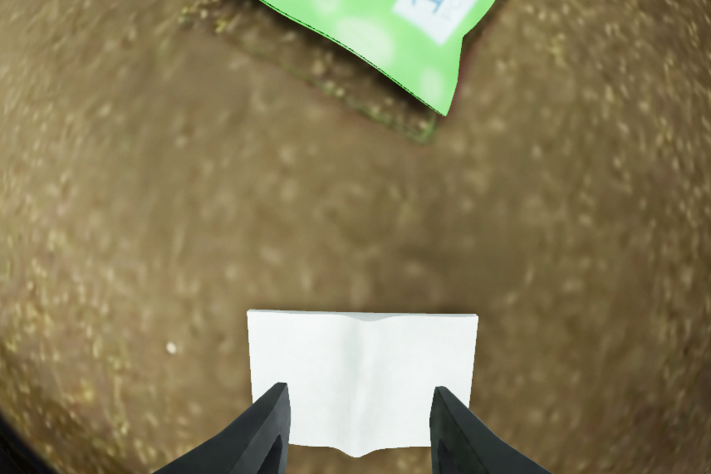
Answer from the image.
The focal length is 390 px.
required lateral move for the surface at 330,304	Left
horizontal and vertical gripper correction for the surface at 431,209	Right 2.2 cm, up 4.4 cm
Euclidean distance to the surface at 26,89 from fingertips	18.8 cm
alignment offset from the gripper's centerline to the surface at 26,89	Left 14.7 cm, up 10.4 cm
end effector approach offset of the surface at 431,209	3.9 cm
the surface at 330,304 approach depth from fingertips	3.0 cm
